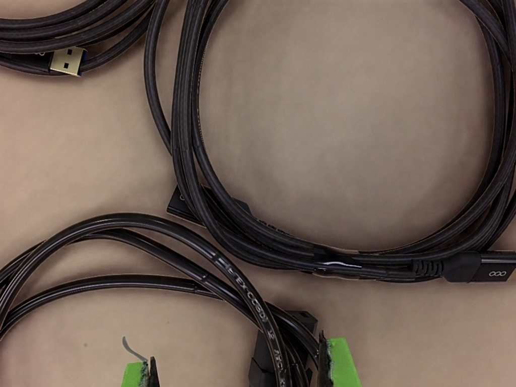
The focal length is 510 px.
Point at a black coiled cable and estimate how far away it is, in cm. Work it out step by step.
Location: (20, 47)
Edges: (78, 4), (78, 76)
Size in the image = 76 - 4 = 72 px
Real size ≈ 3.0 cm
Distance = focal length · real size / size in the image = 510 · 3.0 / 72 = 21.2 cm
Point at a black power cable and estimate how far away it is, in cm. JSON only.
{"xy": [283, 353], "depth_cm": 19.9}
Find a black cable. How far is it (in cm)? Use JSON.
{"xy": [458, 265], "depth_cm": 21.0}
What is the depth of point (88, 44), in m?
0.221
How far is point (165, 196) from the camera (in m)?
0.230
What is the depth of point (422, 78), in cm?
23.0
